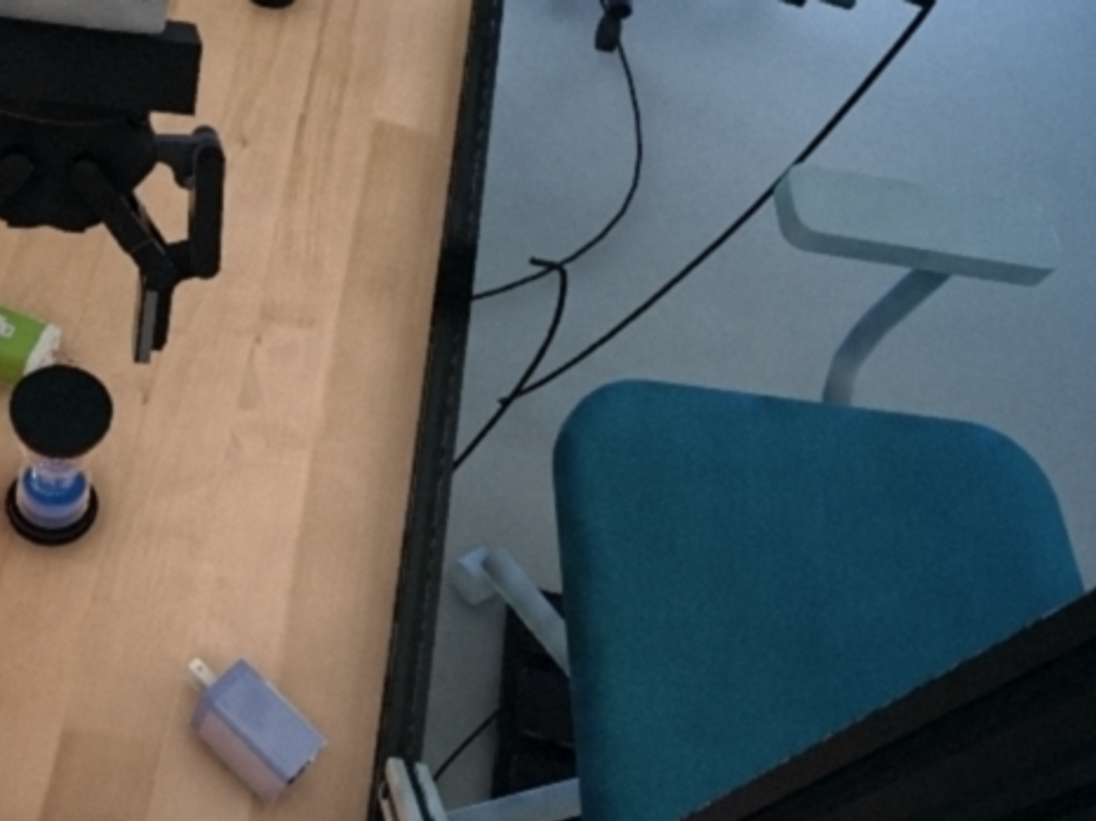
**Question:** Find the depth of the lavender plug adapter at x=259, y=718.
**Answer:** ~598 mm

**Question:** The lavender plug adapter at x=259, y=718 — how long is it?
**Answer:** ~74 mm

**Question:** Which would the camera see as farther away: the hourglass at x=55, y=511 or the chair at x=718, y=584?
**Answer:** The chair

